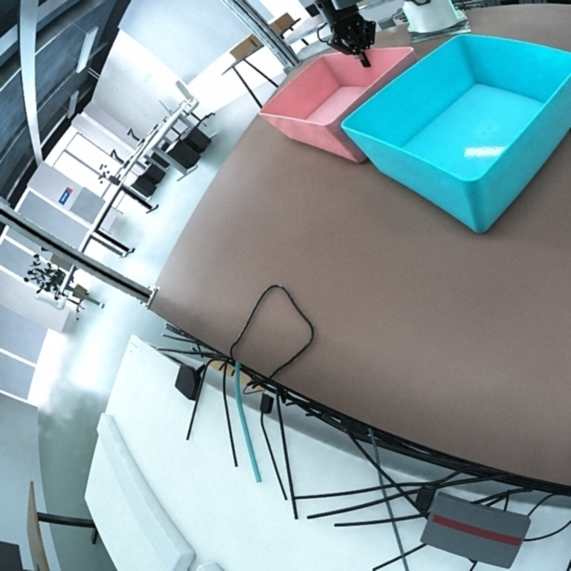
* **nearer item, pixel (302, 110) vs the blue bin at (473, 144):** The blue bin at (473, 144).
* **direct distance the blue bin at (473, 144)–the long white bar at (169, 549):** 78 cm.
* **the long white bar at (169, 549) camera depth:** 30 cm.
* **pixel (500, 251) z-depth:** 25 cm.
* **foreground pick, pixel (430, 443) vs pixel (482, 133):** Pixel (430, 443).
